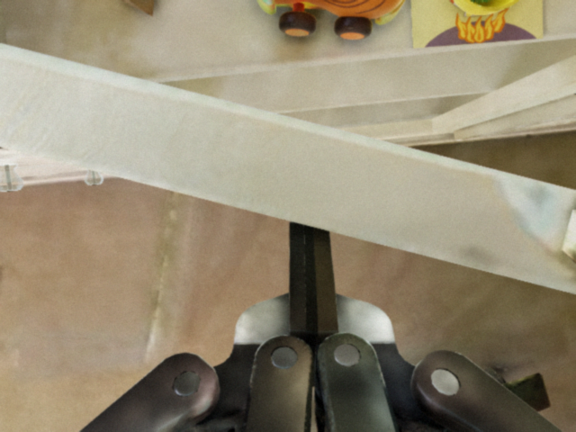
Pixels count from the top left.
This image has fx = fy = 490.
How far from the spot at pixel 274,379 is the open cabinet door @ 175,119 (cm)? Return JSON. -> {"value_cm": 6.6}
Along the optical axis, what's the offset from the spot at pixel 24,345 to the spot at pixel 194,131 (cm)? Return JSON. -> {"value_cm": -100.0}
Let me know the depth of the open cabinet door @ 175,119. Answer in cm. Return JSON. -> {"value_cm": 11.9}
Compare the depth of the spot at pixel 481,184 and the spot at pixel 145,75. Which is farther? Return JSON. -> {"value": "spot at pixel 145,75"}
